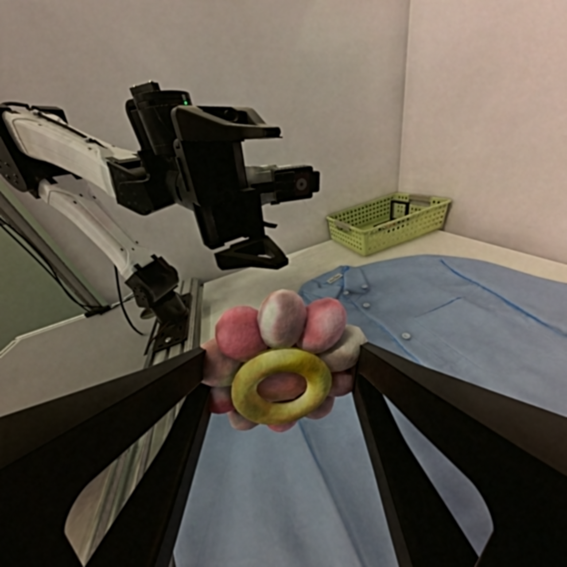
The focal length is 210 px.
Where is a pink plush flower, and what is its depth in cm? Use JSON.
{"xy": [265, 367], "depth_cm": 6.5}
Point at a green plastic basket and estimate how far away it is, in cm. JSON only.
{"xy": [365, 244], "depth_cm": 56.4}
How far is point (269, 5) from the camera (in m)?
0.453
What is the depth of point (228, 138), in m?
0.142
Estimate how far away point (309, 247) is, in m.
0.722
